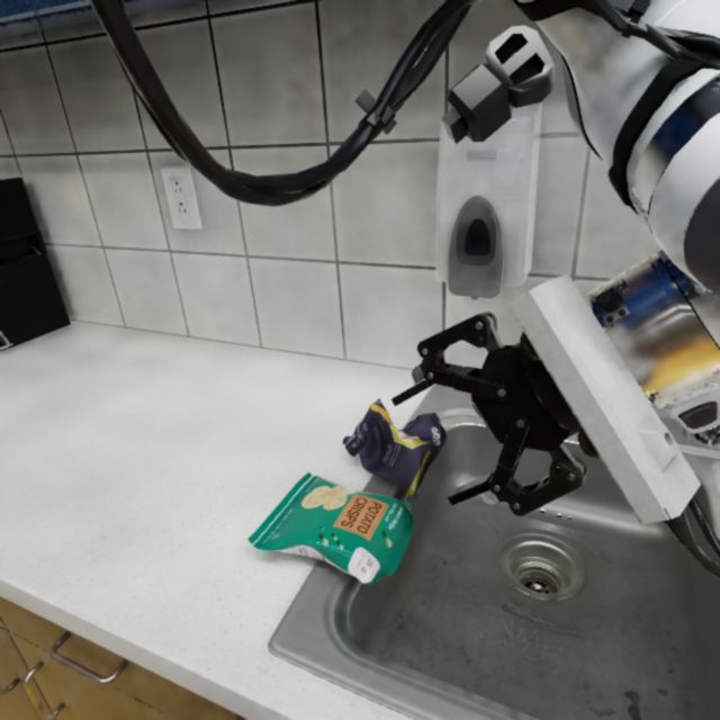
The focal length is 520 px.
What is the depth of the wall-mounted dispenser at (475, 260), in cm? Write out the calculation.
Actual size ≈ 14.8 cm
Endpoints: (475, 195), (475, 300)
Size in the image = 300 − 195 = 105 px
Distance from the camera = focal length × actual size / size in the image = 520 × 14.8 / 105 = 73.3 cm
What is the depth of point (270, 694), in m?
0.452
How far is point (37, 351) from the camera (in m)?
1.179
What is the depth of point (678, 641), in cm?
59.2
